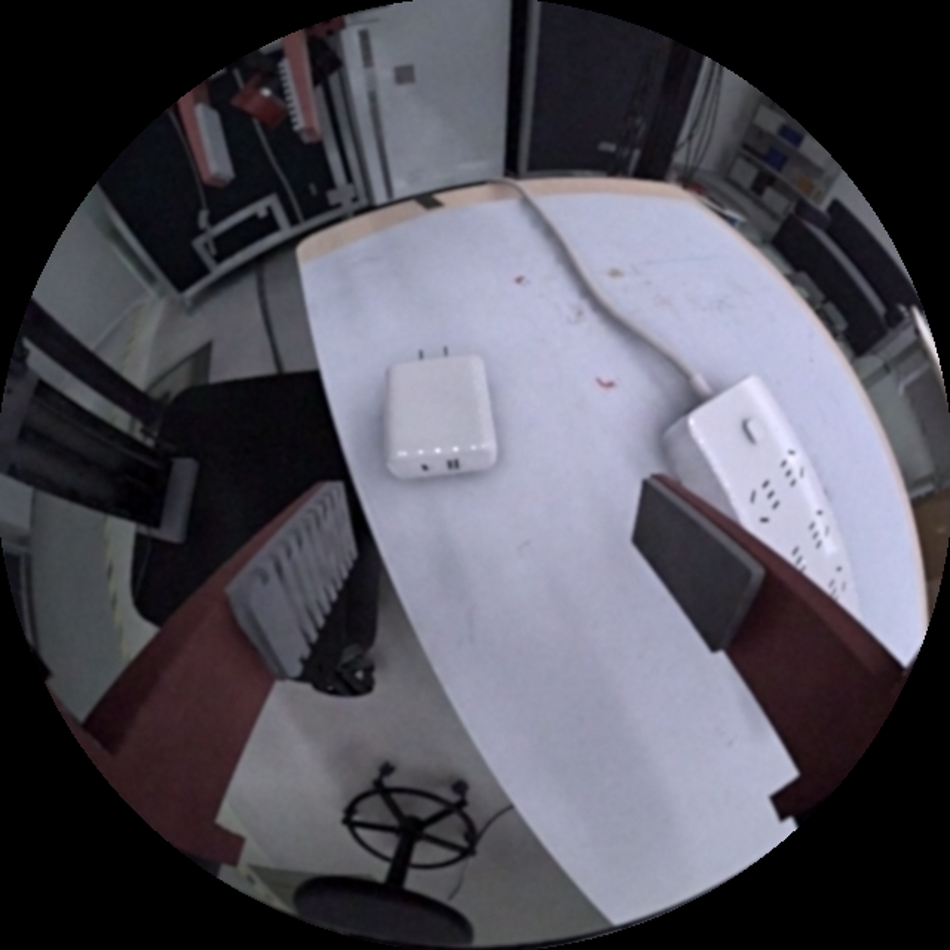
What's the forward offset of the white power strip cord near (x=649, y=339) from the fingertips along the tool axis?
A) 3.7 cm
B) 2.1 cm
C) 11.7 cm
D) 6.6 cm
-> C
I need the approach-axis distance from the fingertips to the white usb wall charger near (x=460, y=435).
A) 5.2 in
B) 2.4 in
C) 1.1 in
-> B
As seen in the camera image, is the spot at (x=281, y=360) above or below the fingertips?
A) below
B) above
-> B
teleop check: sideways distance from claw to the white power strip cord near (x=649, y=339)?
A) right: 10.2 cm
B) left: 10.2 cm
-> A
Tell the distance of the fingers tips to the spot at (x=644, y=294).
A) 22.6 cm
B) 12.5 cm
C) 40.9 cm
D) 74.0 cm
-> A
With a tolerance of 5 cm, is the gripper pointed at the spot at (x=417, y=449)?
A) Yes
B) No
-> A
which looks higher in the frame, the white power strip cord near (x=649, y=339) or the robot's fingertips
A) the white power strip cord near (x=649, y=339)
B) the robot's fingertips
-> A
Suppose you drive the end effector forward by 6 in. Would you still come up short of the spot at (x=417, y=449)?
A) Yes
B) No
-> B
